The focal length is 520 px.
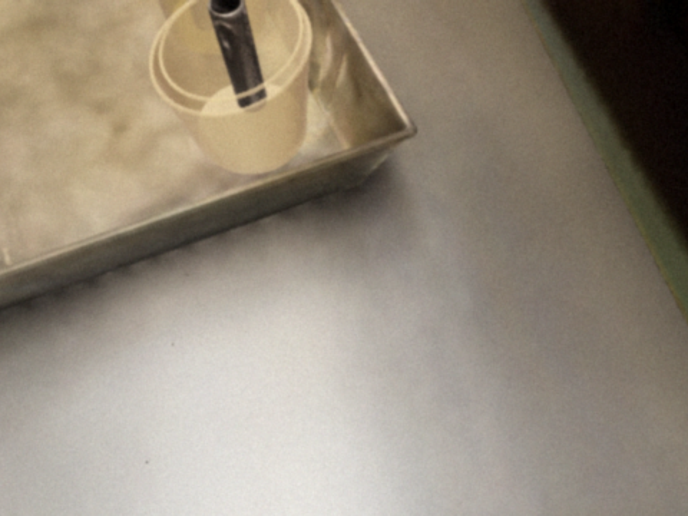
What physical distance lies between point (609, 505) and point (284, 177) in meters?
0.179

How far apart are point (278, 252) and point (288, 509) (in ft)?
0.358

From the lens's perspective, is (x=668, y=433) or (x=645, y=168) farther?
(x=645, y=168)

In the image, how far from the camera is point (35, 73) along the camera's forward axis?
277 millimetres

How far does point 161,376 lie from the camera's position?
8.70 inches

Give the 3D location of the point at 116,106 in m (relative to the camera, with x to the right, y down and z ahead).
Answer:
(-0.121, -0.081, 0.271)

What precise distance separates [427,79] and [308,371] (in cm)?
16.9

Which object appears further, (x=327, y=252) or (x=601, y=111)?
(x=601, y=111)

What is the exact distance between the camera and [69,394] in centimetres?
21.6

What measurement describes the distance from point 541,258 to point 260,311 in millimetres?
131

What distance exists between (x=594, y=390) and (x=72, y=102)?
0.947 ft

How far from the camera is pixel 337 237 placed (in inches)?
9.83

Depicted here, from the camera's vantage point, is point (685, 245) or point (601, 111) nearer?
point (685, 245)

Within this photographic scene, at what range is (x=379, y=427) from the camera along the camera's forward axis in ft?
0.714

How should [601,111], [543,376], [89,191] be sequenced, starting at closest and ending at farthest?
1. [543,376]
2. [89,191]
3. [601,111]

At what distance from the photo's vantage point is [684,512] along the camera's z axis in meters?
0.212

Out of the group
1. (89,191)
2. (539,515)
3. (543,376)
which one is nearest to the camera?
(539,515)

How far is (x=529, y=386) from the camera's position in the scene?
0.227 metres

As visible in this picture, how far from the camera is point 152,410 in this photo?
0.215 meters

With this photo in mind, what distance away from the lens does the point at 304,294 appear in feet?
0.781

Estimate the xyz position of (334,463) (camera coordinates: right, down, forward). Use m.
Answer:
(-0.004, 0.083, 0.211)

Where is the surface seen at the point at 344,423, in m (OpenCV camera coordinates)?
(0.000, 0.068, 0.218)

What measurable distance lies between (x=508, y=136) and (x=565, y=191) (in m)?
0.039
